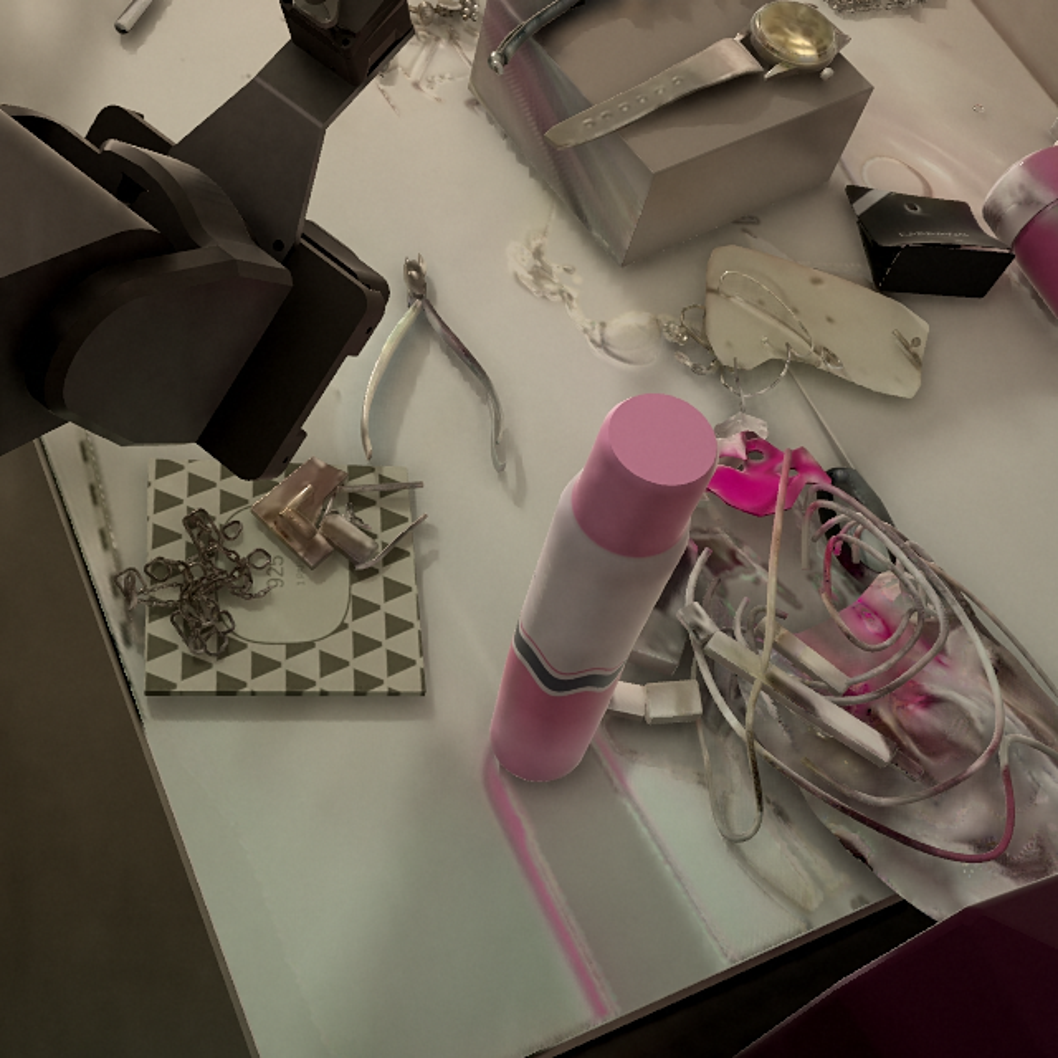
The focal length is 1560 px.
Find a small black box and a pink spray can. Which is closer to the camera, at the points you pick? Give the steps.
Small black box: pixel (931, 230), depth ≈ 69.3 cm
Pink spray can: pixel (610, 503), depth ≈ 39.7 cm
Depths: 39.7 < 69.3
Answer: pink spray can
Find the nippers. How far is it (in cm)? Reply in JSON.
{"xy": [419, 293], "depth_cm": 62.5}
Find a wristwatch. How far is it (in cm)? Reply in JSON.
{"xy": [800, 32], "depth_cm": 66.0}
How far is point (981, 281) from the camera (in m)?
0.68
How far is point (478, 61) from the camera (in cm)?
68.5
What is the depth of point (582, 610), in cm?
43.5
